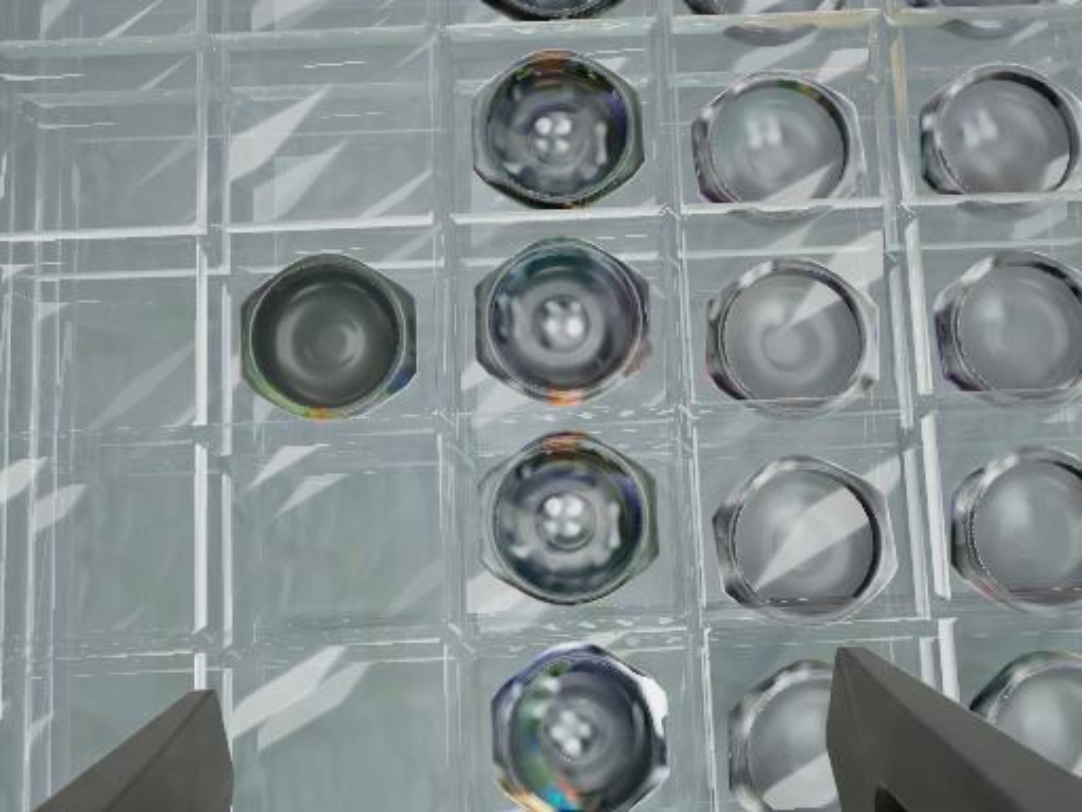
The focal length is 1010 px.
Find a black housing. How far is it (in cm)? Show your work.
Pixel: (571, 324)
Edge pixels: (475, 323), (650, 317)
Apparent size = sqrt((650 - 475)^2 + (323 - 317)^2) = 175 px
Physical size: about 5.2 cm
Distance from the camera = focal length * physical size / apparent size = 1010 * 5.2 / 175 = 30.0 cm
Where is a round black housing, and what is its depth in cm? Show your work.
Pixel: (533, 134)
Edge pixels: (471, 130), (641, 130)
Apparent size = 641 - 471 = 170 px
Physical size: about 5.2 cm
Distance from the camera = focal length * physical size / apparent size = 1010 * 5.2 / 170 = 30.9 cm
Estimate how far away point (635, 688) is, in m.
0.287
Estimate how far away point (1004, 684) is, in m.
0.294
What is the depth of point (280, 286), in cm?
30.1
